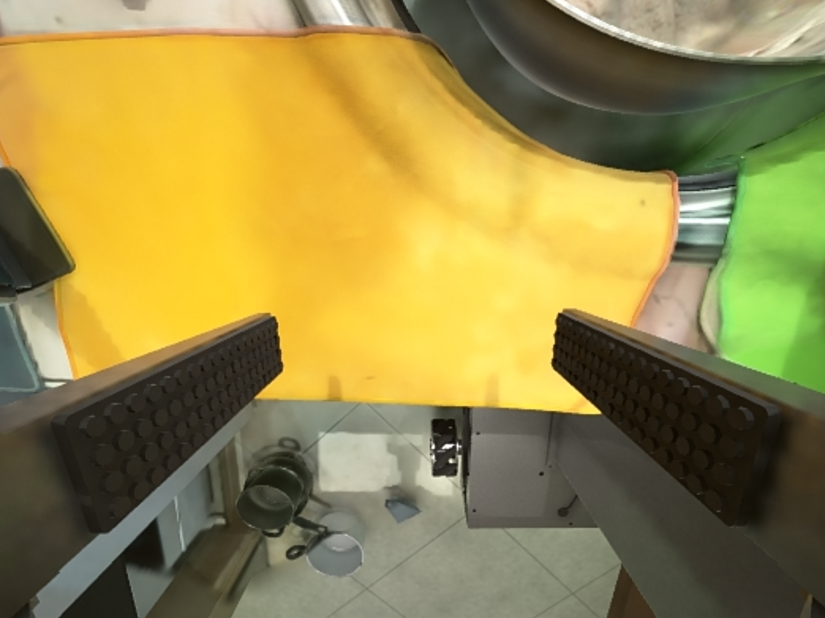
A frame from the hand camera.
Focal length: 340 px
the black angular panel at (x=13, y=241) left/right from fingers: 22.5 centimetres left.
the large round metal container at (x=623, y=73) offset left or right of the gripper: 9.2 centimetres right.
fingertips to pixel (x=229, y=174): 10.1 centimetres left, 6.9 centimetres up and 7.2 centimetres forward.
closer to fingertips, pixel (x=141, y=30) vs pixel (x=318, y=49): Pixel (x=318, y=49).
the black angular panel at (x=13, y=241) up/down from approach axis (gripper frame): 3.5 centimetres up.
TCP approach offset of the large round metal container at (x=623, y=73): 5.1 centimetres.
